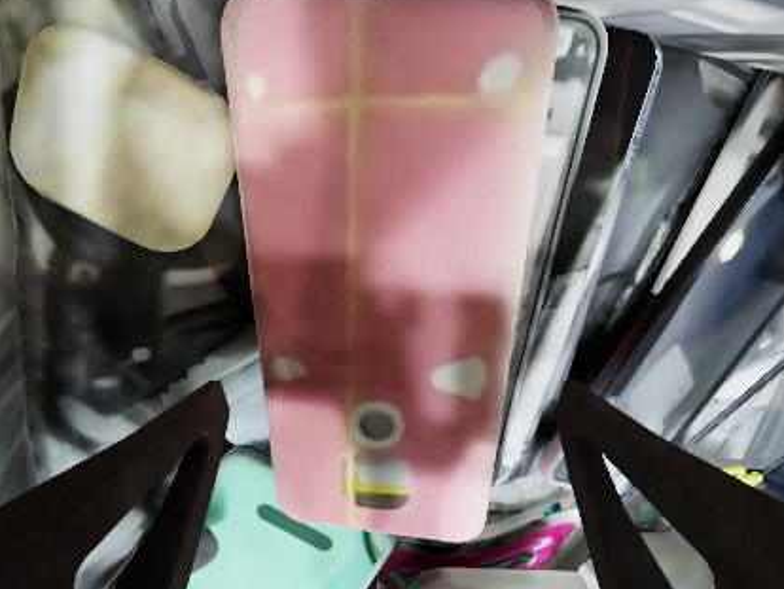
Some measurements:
Prompt: How far does the arm still need to advance before the fingertips are even with the cream rounded case at (163,196), in m?
Response: 0.026

Prompt: How far ahead of the fingertips, in the direction they point, is the pink phone back cover at (383,158), in m?
Response: 0.020

Prompt: I need the distance from the fingertips to point (16,57). Use m.
Response: 0.127

Prompt: Could you tell me how far to the left or right the cream rounded case at (163,196) is from the fingers, in m? Count right as positive.
Response: -0.063

Prompt: Gripper needs to go left or right to reach point (580,182)?
Response: right

Prompt: How far forward must the end effector still travel before its fingertips draw even with point (580,182), in m?
Response: 0.042

